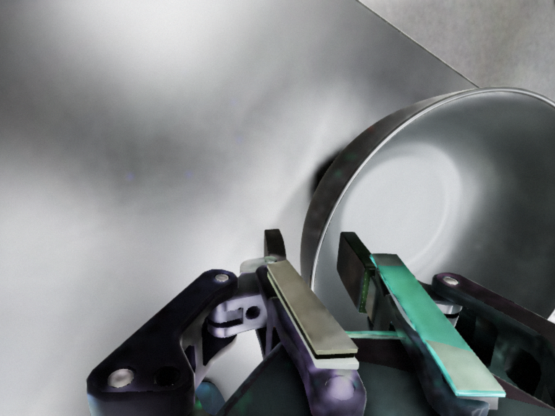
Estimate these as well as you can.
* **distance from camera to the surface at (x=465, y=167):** 9in
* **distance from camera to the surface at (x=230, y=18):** 7in
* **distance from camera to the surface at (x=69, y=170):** 7in
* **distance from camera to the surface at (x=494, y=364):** 5in
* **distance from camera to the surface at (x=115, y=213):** 7in
